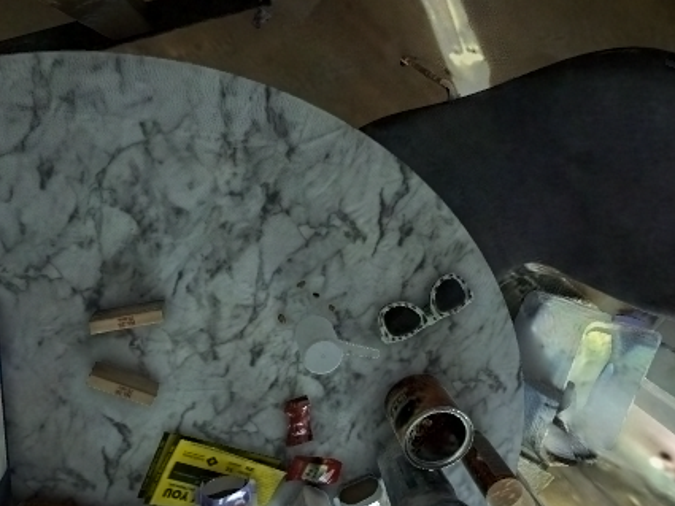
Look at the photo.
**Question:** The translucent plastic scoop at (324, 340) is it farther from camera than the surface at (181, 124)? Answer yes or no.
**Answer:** Yes.

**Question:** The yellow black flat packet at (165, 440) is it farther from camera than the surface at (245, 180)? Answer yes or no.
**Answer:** Yes.

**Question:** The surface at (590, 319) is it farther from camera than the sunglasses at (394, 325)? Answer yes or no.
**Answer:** Yes.

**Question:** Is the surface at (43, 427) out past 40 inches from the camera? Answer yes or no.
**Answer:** No.

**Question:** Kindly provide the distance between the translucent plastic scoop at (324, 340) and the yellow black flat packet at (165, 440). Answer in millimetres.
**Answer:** 240 millimetres.

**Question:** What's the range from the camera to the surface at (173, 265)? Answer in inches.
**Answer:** 17.5 inches.

